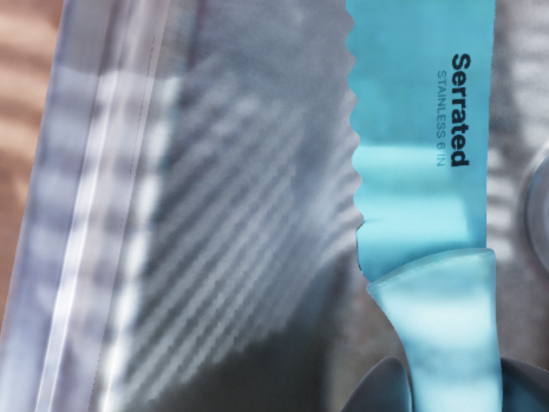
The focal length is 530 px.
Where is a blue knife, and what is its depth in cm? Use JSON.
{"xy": [442, 216], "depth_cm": 13.6}
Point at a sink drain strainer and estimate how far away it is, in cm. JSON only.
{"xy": [541, 241], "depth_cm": 31.0}
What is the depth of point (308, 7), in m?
0.23
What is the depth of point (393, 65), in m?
0.14
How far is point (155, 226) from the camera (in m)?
0.16
